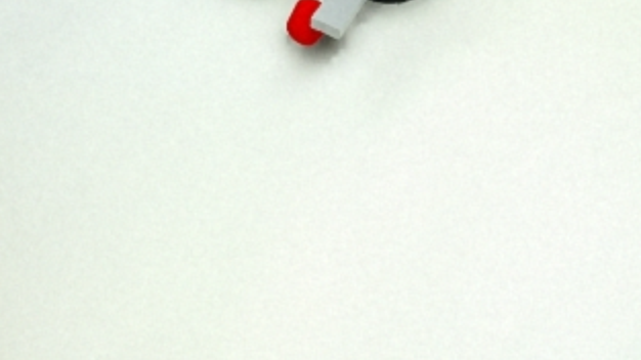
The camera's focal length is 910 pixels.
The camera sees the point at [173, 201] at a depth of 71.1 cm.
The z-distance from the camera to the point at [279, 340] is 65.8 cm.
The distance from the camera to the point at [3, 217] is 70.6 cm.
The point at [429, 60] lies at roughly 77.1 cm from the camera.
